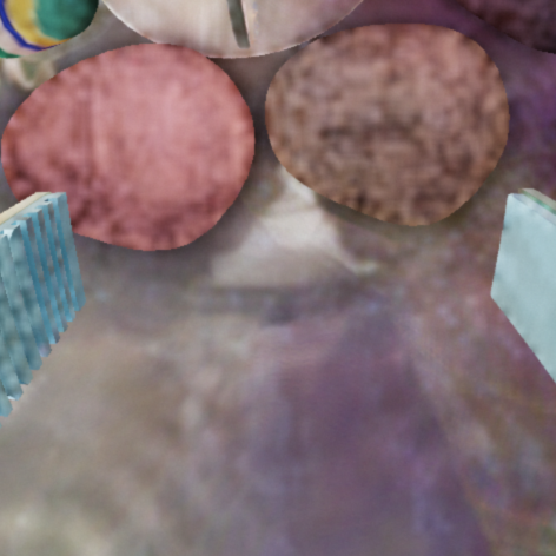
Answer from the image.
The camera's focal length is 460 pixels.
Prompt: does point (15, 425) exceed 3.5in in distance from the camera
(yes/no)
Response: Yes

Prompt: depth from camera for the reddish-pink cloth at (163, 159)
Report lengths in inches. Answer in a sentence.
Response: The reddish-pink cloth at (163, 159) is at a depth of 9.6in.

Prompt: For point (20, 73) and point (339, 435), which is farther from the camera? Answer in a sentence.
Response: In this photo, of point (20, 73) and point (339, 435), the more distant one is point (20, 73).

